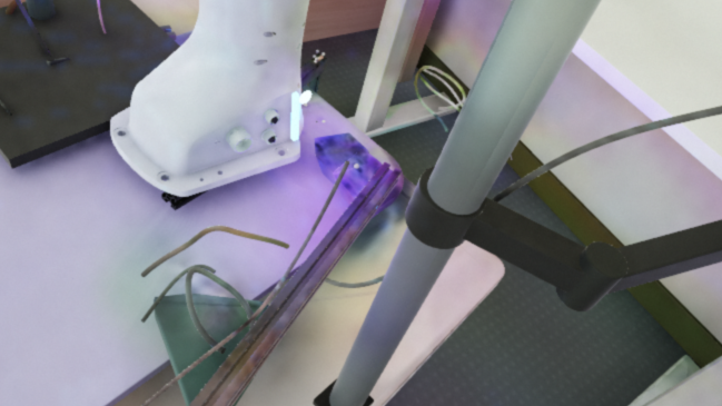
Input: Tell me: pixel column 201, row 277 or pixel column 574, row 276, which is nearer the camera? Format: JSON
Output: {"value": "pixel column 574, row 276"}
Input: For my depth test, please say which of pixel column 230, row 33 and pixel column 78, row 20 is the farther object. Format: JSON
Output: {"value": "pixel column 78, row 20"}
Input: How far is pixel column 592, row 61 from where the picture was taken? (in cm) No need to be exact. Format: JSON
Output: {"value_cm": 71}
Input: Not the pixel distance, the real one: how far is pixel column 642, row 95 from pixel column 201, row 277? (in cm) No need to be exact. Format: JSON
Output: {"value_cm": 55}
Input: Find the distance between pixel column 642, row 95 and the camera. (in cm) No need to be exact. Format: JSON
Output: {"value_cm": 67}
